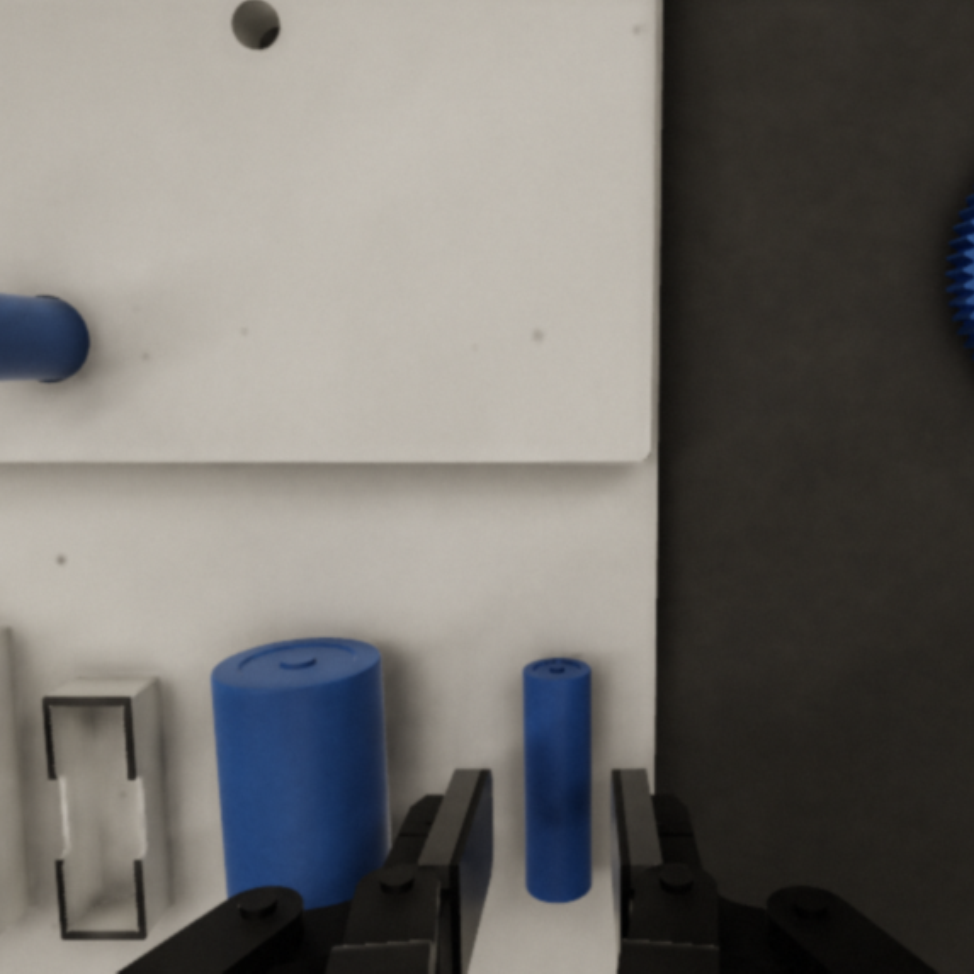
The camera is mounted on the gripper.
Prompt: Guess the length of the thin blue cylinder at (561,769). A rough figure will do. Spell it out.
Response: five centimetres

Prompt: Would the thin blue cylinder at (561,769) make it through a 3.4 centimetres-wide passage? (yes/no)
Response: yes

Prompt: What's the camera's distance to the thin blue cylinder at (561,769)? A rough figure will do. Spell it out.
Response: nineteen centimetres

